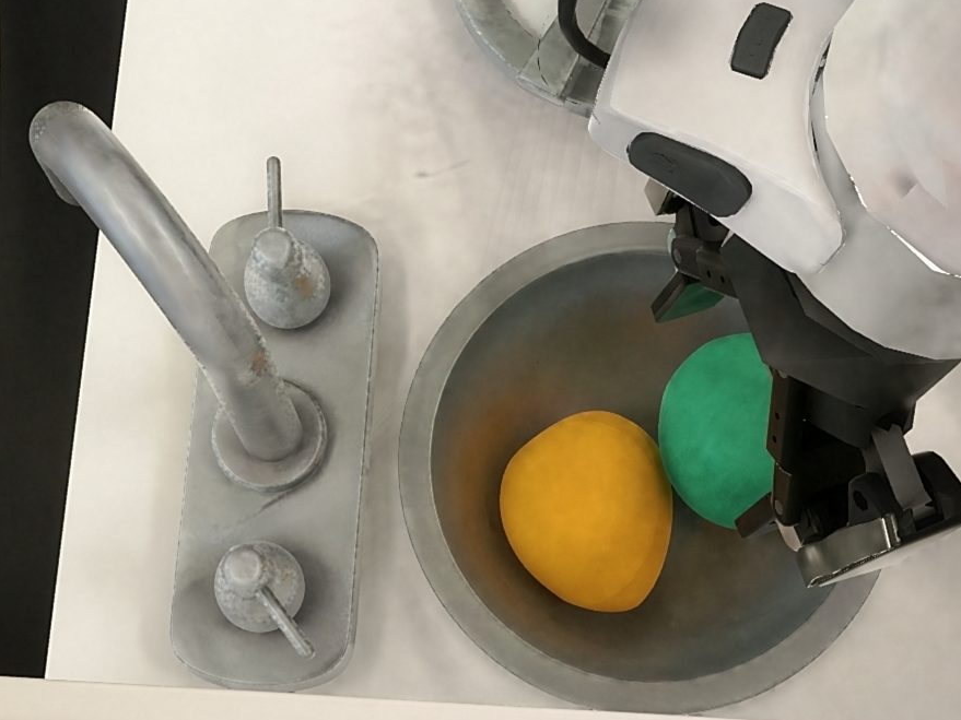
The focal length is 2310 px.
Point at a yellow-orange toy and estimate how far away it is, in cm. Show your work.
Location: (620, 496)
Edges: (586, 412), (586, 608)
Size in the image = 608 - 412 = 196 px
Actual size ~ 6.5 cm
Depth = focal length * actual size / size in the image = 2310 * 6.5 / 196 = 76.6 cm
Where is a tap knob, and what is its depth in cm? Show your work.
Location: (243, 589)
Edges: (221, 609), (303, 596)
Size in the image = sqrt((303 - 221)**2 + (609 - 596)**2) = 83 px
Actual size ~ 2.6 cm
Depth = focal length * actual size / size in the image = 2310 * 2.6 / 83 = 72.4 cm
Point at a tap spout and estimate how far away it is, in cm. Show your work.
Location: (93, 175)
Edges: (149, 294), (207, 251)
Size in the image = sqrt((207 - 149)**2 + (294 - 251)**2) = 72 px
Actual size ~ 1.9 cm
Depth = focal length * actual size / size in the image = 2310 * 1.9 / 72 = 61.0 cm
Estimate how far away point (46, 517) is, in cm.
119.0
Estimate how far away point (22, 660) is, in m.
1.21
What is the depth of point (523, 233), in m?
0.79
